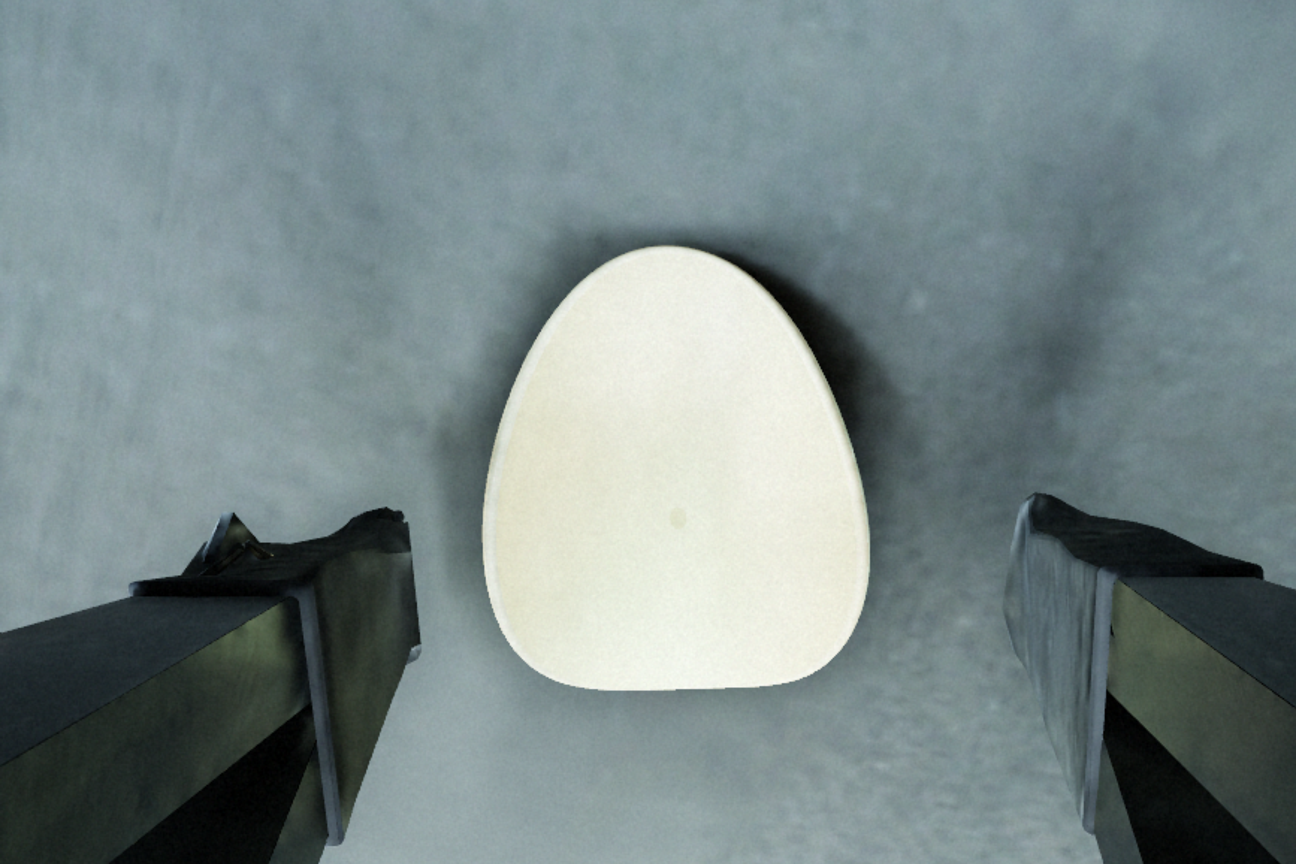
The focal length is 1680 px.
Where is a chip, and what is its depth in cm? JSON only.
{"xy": [598, 541], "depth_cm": 15.8}
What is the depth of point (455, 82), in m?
0.14
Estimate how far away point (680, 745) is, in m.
0.18
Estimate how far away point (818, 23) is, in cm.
14.3
